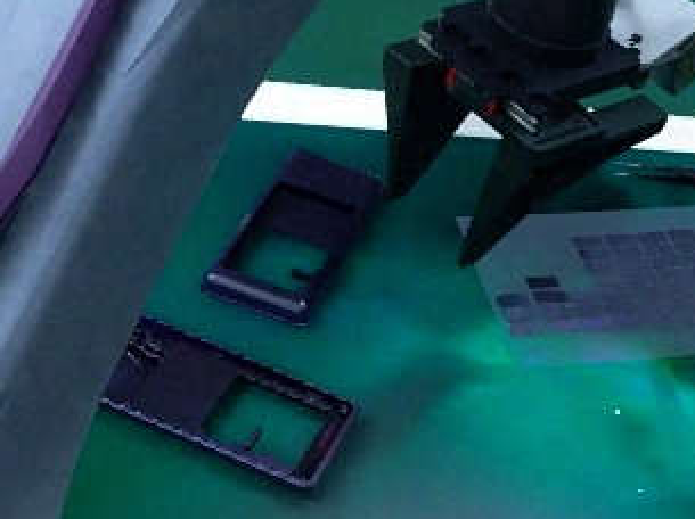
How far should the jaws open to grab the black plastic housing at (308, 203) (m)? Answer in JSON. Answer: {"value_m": 0.054}
